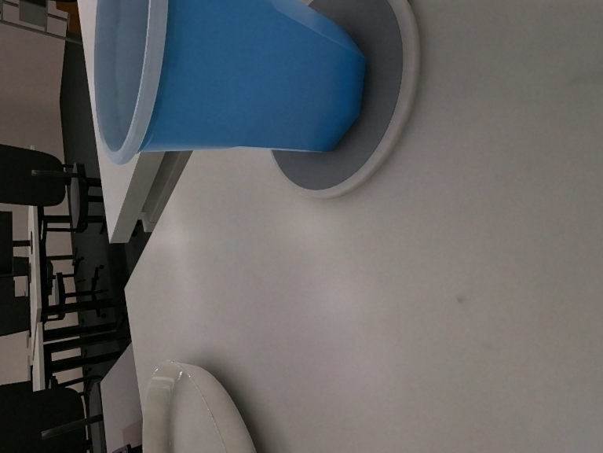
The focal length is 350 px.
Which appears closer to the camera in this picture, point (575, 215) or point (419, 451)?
point (575, 215)

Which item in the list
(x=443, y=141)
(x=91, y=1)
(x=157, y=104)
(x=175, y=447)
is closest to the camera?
(x=157, y=104)

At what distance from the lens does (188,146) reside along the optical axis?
0.106 m

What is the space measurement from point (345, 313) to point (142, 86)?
107mm

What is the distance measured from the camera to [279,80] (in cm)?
10.2

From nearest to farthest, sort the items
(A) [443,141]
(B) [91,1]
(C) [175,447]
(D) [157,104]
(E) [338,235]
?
1. (D) [157,104]
2. (A) [443,141]
3. (E) [338,235]
4. (C) [175,447]
5. (B) [91,1]

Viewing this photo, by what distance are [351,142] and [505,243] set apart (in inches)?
2.51

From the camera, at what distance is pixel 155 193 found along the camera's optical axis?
474mm

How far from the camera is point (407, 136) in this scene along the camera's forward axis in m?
0.120

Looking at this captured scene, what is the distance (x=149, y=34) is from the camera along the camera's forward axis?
0.239 ft

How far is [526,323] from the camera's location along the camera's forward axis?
0.093 meters

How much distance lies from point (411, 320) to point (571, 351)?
0.044 meters

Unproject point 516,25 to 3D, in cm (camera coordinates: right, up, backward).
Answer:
(5.7, 5.3, -9.4)

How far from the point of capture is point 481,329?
102 mm

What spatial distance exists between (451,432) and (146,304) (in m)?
0.328

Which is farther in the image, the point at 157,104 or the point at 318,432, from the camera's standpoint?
the point at 318,432

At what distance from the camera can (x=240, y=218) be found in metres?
0.210

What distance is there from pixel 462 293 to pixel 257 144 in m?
0.080

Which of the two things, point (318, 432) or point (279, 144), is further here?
point (318, 432)

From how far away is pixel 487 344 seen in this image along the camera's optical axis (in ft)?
0.330

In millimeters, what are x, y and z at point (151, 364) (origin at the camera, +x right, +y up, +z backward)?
(-150, -138, -354)

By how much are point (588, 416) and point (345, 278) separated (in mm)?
81

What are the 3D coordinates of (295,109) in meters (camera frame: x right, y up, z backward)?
(-0.002, 0.037, -0.112)
